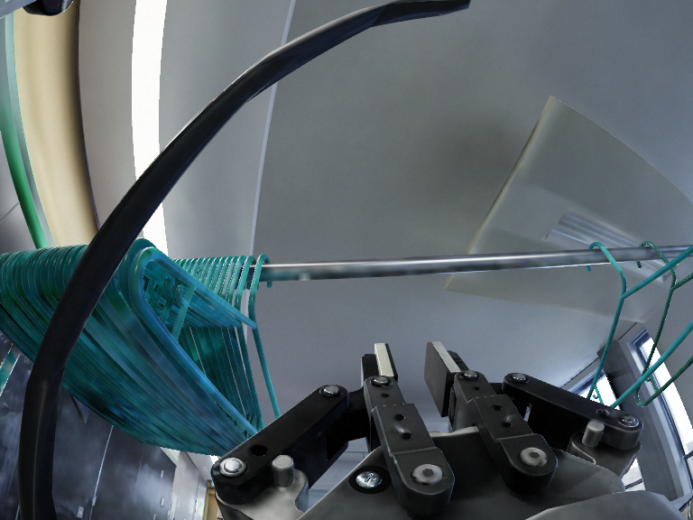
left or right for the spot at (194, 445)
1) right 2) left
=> 2
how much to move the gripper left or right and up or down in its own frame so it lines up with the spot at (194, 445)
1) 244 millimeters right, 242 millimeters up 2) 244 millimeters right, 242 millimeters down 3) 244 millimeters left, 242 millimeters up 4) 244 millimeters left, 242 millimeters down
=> 4
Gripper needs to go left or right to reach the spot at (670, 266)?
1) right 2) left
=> 1
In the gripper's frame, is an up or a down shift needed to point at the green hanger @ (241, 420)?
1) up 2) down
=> 2
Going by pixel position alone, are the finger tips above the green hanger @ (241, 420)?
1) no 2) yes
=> 2
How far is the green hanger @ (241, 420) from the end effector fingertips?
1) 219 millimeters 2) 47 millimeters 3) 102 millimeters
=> 1
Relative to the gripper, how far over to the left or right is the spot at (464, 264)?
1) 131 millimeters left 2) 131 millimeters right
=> 2
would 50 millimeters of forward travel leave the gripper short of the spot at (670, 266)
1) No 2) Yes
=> 2
